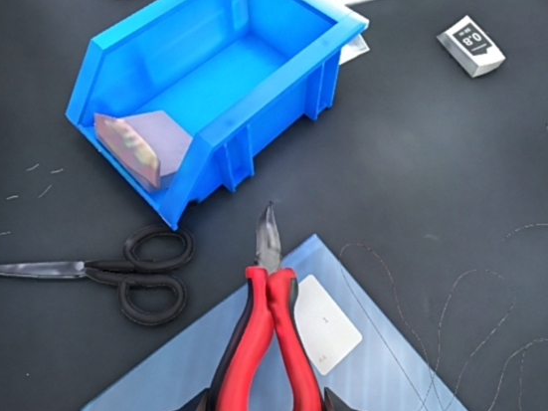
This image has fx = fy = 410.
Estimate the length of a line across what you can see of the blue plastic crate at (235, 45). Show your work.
Actual span: about 13.3 cm
Opposite edges: (157, 0), (276, 136)
Apparent span = sqrt((276 - 157)^2 + (136 - 0)^2) = 181 px
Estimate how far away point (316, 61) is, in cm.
27.3
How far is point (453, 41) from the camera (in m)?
0.372
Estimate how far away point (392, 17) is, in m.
0.406
